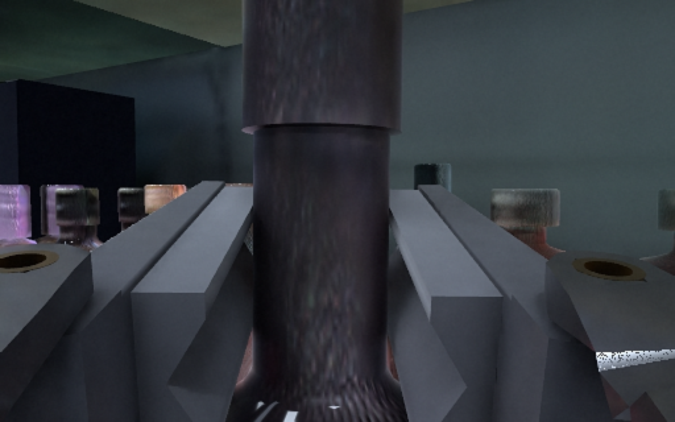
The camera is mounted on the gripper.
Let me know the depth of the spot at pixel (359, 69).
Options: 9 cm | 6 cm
9 cm

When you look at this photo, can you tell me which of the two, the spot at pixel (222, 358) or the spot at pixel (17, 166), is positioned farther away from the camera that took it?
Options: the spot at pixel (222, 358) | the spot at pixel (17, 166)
the spot at pixel (17, 166)

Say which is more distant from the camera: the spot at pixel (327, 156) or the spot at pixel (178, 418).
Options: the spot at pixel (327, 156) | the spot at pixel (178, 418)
the spot at pixel (327, 156)

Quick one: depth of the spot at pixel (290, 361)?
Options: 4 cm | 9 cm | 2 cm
9 cm

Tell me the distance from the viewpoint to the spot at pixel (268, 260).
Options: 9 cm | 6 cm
9 cm

